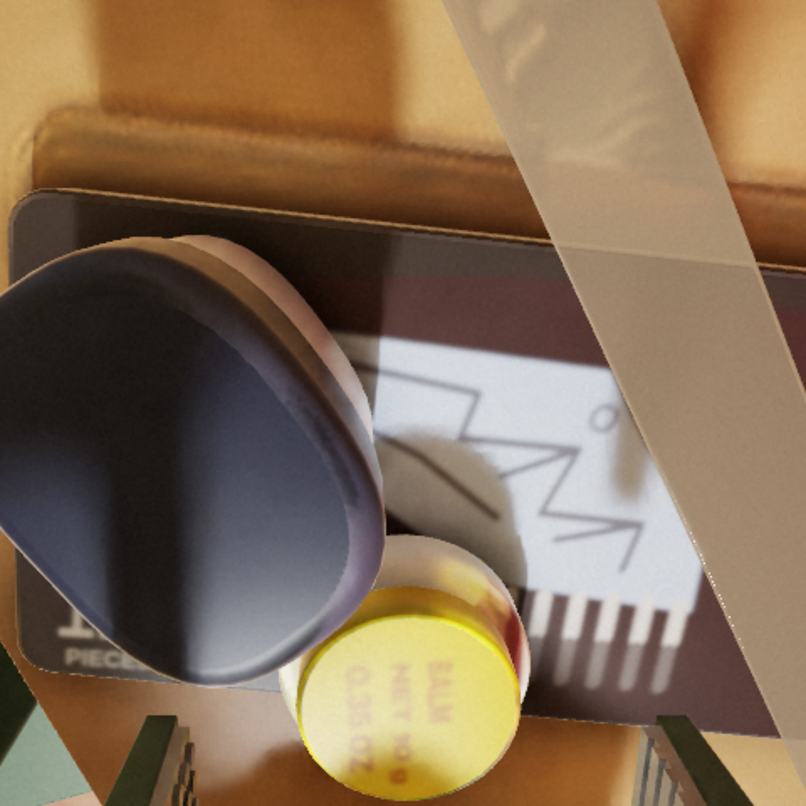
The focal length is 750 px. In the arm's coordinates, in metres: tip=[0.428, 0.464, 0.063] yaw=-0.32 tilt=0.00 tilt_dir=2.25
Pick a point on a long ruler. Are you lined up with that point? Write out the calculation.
Long ruler: pixel (601, 61)
Where the gripper would land: (408, 716)
Gap right in the picture ~ 0.030 m
Gap up in the picture ~ 0.110 m
Picture right, in the arm's axes = (cos(yaw), sin(yaw)) = (cos(-0.32), sin(-0.32)) = (0.949, -0.315)
Picture up, in the arm's axes = (-sin(yaw), cos(yaw)) = (0.315, 0.949)
Move = gap right * picture right + gap up * picture up = 0.030 * (0.949, -0.315) + 0.110 * (0.315, 0.949) = (0.063, 0.095) m
Goal = tip + move = (0.428, 0.464) + (0.063, 0.095) = (0.491, 0.559) m
Distance to move = sqrt(0.063**2 + 0.095**2) = 0.114 m
Lined up (within 0.02 m)? 0.114 >= 0.02, so no
